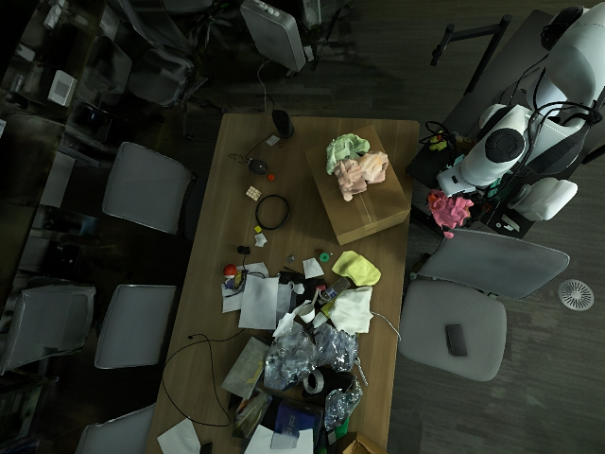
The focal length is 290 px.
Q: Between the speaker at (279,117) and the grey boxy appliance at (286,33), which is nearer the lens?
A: The speaker
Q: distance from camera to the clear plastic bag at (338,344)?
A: 4.5 feet
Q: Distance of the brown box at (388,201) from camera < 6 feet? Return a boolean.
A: True
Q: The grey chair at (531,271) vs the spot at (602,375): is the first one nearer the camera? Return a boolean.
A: True
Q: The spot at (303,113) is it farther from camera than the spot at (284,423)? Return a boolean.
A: True
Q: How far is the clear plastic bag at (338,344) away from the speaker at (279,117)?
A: 4.0 feet
